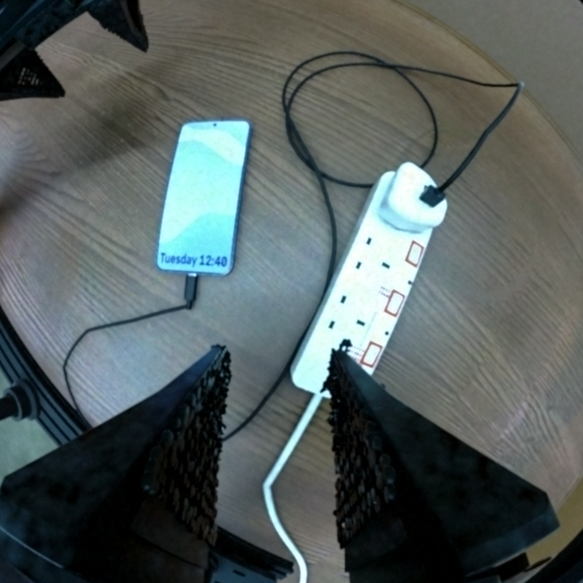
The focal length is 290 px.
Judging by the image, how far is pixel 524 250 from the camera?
25.5cm

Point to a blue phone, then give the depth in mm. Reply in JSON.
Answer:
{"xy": [202, 235], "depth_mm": 244}

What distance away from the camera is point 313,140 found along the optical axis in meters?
0.255

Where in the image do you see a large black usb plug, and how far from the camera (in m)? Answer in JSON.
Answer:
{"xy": [434, 196], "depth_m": 0.174}

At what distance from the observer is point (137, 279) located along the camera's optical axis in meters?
0.252

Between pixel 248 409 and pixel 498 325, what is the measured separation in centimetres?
27.6

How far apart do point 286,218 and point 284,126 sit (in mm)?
99

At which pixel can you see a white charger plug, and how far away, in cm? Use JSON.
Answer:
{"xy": [397, 192], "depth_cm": 18.8}

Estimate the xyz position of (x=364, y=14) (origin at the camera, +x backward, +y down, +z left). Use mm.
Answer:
(-260, -393, -102)

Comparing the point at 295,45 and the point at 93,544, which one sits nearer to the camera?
the point at 93,544

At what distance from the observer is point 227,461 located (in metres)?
0.249

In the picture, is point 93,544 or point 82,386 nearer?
point 93,544

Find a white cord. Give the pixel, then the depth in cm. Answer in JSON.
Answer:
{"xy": [311, 410], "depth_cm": 23.8}

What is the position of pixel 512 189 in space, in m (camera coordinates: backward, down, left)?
(-0.256, -0.124, -0.266)

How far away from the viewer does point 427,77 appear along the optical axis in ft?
0.846

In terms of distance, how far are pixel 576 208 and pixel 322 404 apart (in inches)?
17.86

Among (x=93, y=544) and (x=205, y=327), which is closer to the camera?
(x=93, y=544)

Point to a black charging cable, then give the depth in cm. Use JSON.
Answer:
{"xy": [464, 162], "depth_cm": 14.8}

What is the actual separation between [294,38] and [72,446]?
1.351 ft

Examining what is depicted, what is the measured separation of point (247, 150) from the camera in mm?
246

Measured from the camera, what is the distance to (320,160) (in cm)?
25.5

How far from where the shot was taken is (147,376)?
0.822 ft
